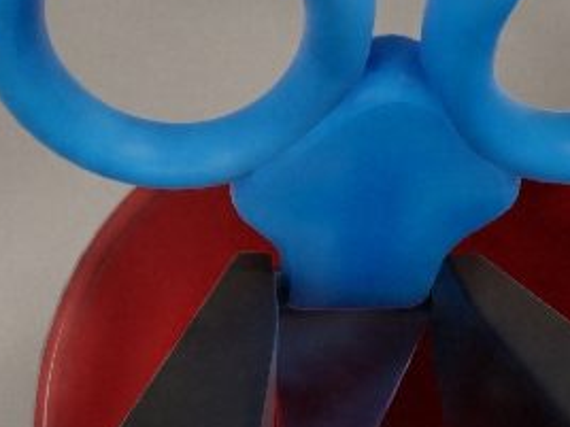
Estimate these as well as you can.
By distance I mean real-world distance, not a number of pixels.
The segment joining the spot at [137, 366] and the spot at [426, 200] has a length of 8 cm.
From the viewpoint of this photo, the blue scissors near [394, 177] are 7 cm away.
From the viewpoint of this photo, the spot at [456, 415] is 8 cm away.
